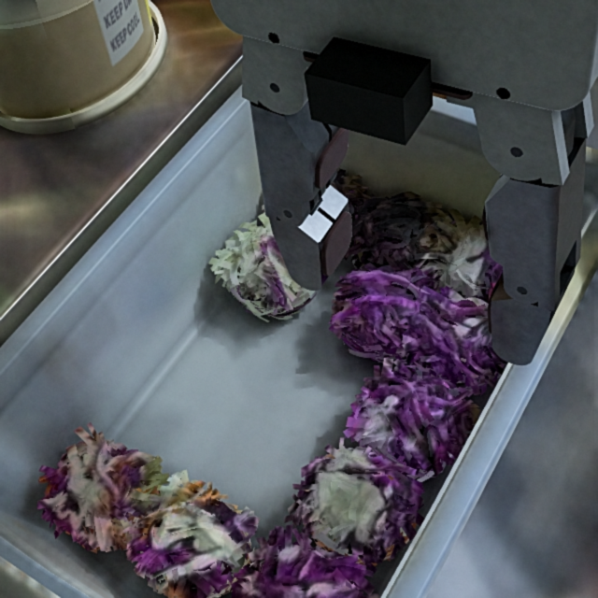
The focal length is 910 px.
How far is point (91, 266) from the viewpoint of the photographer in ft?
1.898

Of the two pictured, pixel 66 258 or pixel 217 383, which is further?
pixel 217 383

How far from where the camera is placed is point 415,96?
1.072 feet

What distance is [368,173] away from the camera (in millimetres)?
684

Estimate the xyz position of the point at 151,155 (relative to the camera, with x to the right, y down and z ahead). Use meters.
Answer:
(-0.100, -0.098, 0.620)

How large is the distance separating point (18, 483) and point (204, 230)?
214mm

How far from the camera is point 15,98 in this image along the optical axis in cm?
63.3

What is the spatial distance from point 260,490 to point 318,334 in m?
0.127

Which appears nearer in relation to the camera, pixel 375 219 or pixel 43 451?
pixel 43 451

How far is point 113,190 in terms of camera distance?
23.74 inches

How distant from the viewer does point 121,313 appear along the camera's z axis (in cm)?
60.7

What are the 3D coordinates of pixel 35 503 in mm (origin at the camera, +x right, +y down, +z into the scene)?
(-171, 132, 587)

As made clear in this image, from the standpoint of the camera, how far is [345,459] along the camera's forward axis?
1.798 feet

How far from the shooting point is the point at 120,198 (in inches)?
23.85

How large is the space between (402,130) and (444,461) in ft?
0.904

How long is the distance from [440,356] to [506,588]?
146 millimetres

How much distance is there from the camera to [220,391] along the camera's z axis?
0.641 meters

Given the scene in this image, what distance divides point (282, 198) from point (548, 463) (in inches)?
10.42

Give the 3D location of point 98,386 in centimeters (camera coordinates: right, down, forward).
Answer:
(-13.4, 5.8, 60.7)

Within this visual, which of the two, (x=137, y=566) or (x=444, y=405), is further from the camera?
(x=444, y=405)

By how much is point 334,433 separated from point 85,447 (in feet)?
0.535

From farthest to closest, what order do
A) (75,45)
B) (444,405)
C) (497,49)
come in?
1. (75,45)
2. (444,405)
3. (497,49)

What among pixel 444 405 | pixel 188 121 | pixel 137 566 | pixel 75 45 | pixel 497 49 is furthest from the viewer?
pixel 188 121
